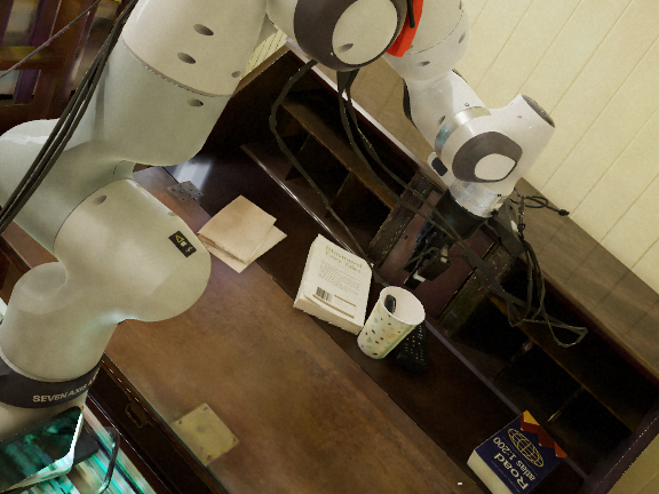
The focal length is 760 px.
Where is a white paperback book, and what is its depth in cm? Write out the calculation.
Location: (328, 292)
Edge pixels: (304, 270), (368, 298)
Size in pixels = √((368 − 304)² + (298 − 270)²) = 70 px
Physical size ≈ 13.0 cm
Depth = focal length × physical size / size in pixels = 760 × 13.0 / 70 = 141.1 cm
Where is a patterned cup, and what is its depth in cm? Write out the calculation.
Location: (374, 337)
Edge pixels: (359, 345), (413, 295)
Size in pixels = √((413 − 359)² + (345 − 295)²) = 74 px
Physical size ≈ 13.1 cm
Depth = focal length × physical size / size in pixels = 760 × 13.1 / 74 = 134.5 cm
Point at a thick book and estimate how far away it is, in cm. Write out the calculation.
Location: (518, 455)
Edge pixels: (494, 434), (540, 486)
Size in pixels = √((540 − 494)² + (486 − 434)²) = 69 px
Physical size ≈ 11.2 cm
Depth = focal length × physical size / size in pixels = 760 × 11.2 / 69 = 123.4 cm
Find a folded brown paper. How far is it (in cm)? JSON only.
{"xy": [239, 245], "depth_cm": 136.5}
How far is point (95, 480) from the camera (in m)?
0.976
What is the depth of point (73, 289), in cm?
75.3
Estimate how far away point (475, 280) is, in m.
1.436
